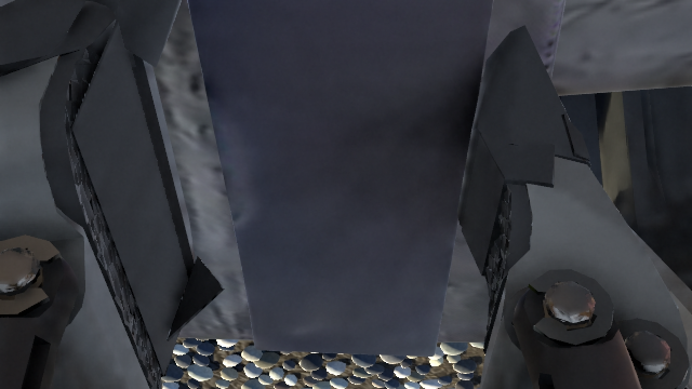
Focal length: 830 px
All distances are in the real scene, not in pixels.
Straight-line distance, the spot at pixel (589, 324) to the spot at pixel (594, 223): 2.1 cm.
The spot at pixel (589, 324) has a depth from the camera of 8.3 cm.
The distance separating the spot at pixel (656, 217) and the spot at pixel (214, 55) is roughly 73.8 cm.
